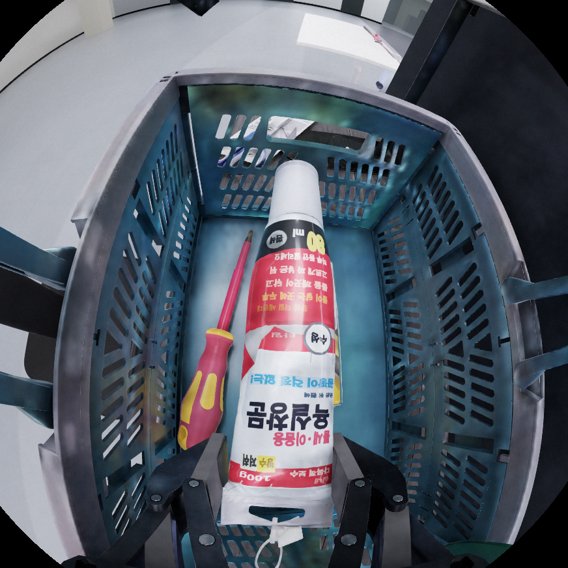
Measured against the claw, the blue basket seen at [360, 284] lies right.
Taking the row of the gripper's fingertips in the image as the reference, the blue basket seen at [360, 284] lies above it.
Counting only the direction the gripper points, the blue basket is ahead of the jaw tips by 12.0 cm.
